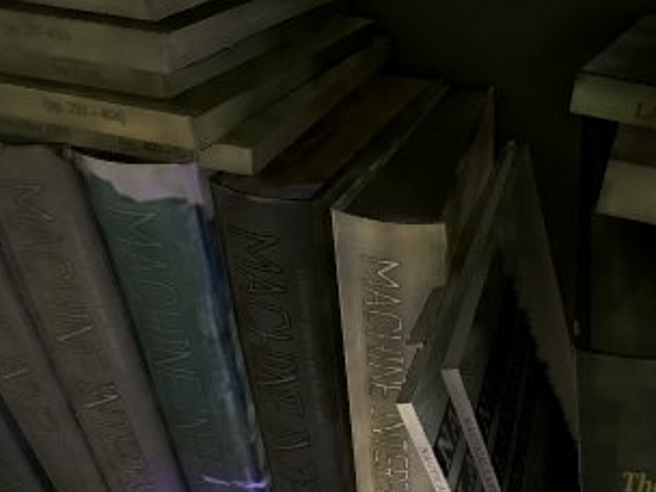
1. Need depth of the grey book seen at (111,374) from the camera. Use centimetres.
26.6 centimeters
2. What's the camera depth reading for the spot at (193,11)? Use centimetres.
21.2 centimeters
3. In this photo, does the spot at (633,411) lie less than 20 centimeters from the point the shot was taken from? (yes/no)
Yes
4. Can you tell how much farther the camera is from the spot at (654,39) than from the spot at (426,385)? Use centimetres.
4.1 centimeters
5. Which object has the greater depth, the spot at (100,268) or the spot at (458,454)?
The spot at (100,268)
6. Less than 40 centimeters from the camera: is that where the spot at (445,320) is? (yes/no)
Yes
7. Can you estimate how far the grey book seen at (111,374) is from the spot at (654,39)? Use centimetres.
24.2 centimeters
